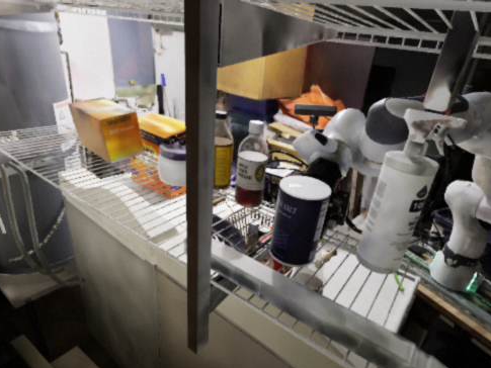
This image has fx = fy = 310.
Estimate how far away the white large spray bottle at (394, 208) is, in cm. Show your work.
Actual size: about 20.7 cm
Opposite edges: (374, 271), (412, 157)
Size in pixels = sqrt((412 - 374)^2 + (271 - 157)^2) = 120 px
Distance = focal length * actual size / size in pixels = 310 * 20.7 / 120 = 53.5 cm
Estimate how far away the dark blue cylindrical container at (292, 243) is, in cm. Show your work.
Actual size: about 15.8 cm
Opposite edges: (286, 265), (308, 177)
Size in pixels = sqrt((308 - 286)^2 + (265 - 177)^2) = 91 px
Distance = focal length * actual size / size in pixels = 310 * 15.8 / 91 = 53.8 cm
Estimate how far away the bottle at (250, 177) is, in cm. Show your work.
Actual size: about 16.7 cm
Opposite edges: (248, 208), (255, 133)
Size in pixels = sqrt((255 - 248)^2 + (208 - 133)^2) = 75 px
Distance = focal length * actual size / size in pixels = 310 * 16.7 / 75 = 69.0 cm
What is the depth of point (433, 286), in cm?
119.2
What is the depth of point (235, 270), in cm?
47.1
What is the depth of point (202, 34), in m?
0.297
